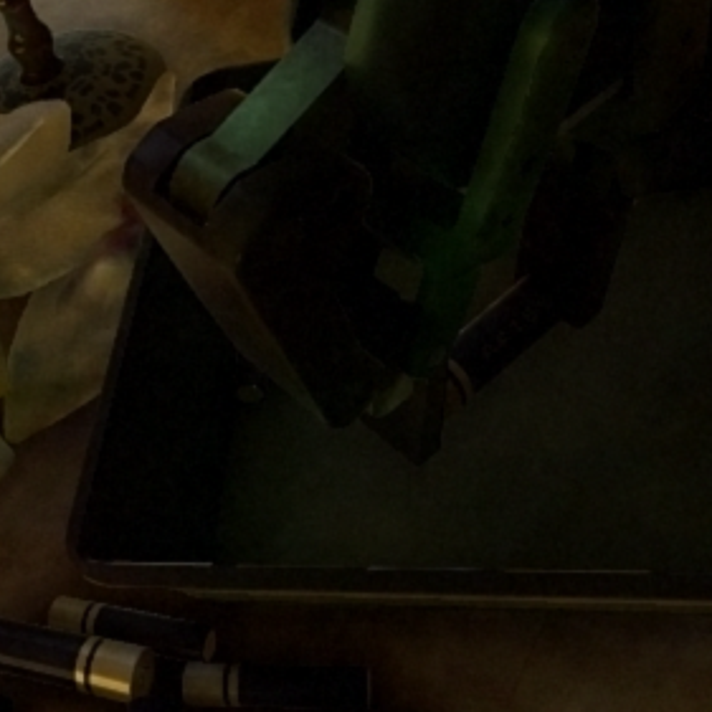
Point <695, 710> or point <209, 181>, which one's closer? point <209, 181>
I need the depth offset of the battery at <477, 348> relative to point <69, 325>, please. around -3cm
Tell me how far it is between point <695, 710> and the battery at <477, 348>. around 9cm
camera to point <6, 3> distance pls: around 34cm
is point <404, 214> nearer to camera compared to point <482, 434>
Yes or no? yes
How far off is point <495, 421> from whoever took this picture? around 24cm
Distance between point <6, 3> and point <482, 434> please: around 24cm
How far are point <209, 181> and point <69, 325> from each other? around 15cm
